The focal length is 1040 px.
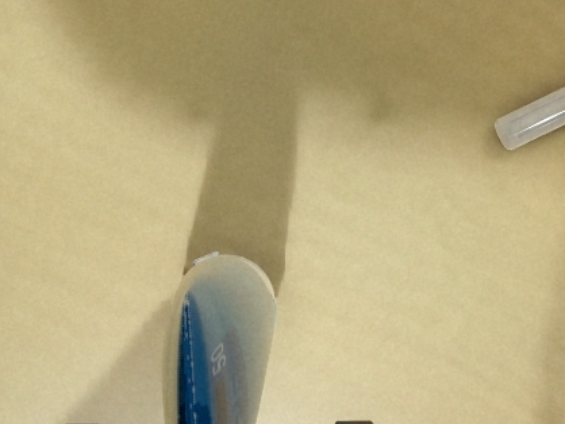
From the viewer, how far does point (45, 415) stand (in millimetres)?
317

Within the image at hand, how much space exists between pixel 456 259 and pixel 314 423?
66mm

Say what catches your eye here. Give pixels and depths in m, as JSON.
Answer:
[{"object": "blue tube", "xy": [238, 336], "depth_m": 0.204}]

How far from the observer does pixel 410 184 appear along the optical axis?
1.018 feet

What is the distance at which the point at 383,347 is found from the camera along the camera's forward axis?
1.037 ft

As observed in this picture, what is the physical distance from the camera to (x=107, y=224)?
0.311 metres

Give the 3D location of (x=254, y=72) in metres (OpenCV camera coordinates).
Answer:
(-0.008, -0.041, 0.306)

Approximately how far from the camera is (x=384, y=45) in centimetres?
30.6

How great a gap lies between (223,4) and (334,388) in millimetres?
120

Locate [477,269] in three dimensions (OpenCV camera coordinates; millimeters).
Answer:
(59, 17, 314)

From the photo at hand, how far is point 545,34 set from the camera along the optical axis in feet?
1.003

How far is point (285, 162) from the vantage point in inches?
12.18

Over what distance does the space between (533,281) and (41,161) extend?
0.152 metres

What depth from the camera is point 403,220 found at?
31.2 centimetres

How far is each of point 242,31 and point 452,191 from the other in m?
0.078
